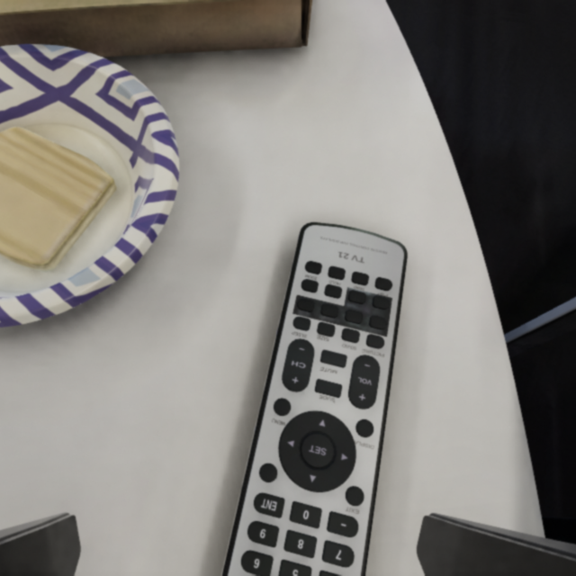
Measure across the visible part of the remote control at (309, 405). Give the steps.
Physical size ≈ 5.0 cm
Edges: (262, 395), (385, 423)
Size in pixels = sqrt((385 - 262)^2 + (423 - 395)^2) = 126 px
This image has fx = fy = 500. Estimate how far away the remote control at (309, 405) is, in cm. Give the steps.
Depth = focal length * physical size / size in pixels = 500 * 5.0 / 126 = 19.8 cm
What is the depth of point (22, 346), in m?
0.232
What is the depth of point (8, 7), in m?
0.229
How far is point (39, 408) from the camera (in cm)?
22.1
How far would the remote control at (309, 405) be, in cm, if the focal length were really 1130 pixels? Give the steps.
Depth = focal length * physical size / size in pixels = 1130 * 5.0 / 126 = 44.8 cm
